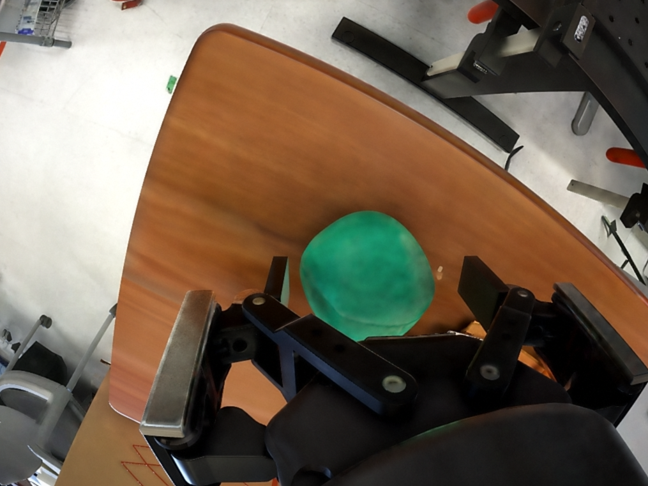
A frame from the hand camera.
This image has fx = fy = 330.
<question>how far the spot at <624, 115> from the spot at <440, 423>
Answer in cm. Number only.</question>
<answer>27.2</answer>
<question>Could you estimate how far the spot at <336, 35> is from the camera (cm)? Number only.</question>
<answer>74.4</answer>
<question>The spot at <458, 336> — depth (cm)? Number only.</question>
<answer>9.6</answer>
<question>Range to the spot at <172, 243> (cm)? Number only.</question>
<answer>19.3</answer>
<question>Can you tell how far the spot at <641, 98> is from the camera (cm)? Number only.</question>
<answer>16.5</answer>
